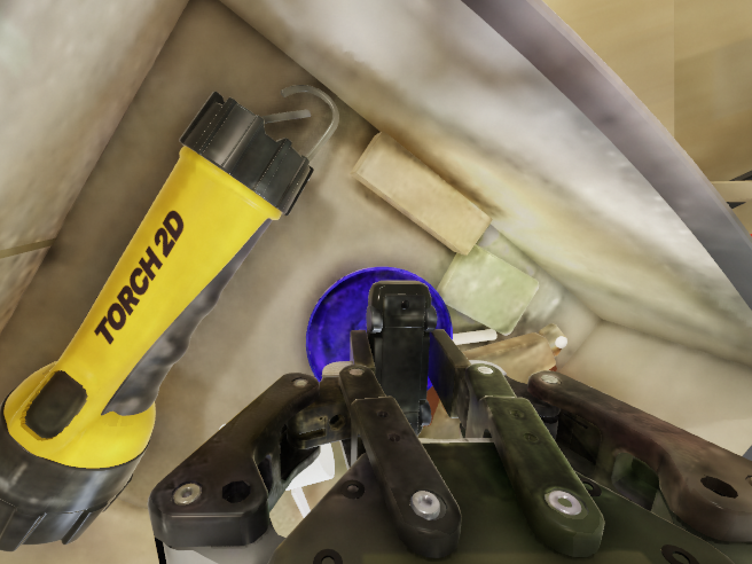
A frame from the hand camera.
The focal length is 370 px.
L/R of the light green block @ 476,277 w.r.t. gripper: Right.
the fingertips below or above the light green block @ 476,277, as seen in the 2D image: Below.
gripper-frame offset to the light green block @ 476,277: 2.2 inches right / 0.8 inches up / 2.1 inches forward.
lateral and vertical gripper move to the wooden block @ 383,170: 0.1 inches left / 3.1 inches up.
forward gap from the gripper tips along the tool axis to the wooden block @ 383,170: 1.6 inches.
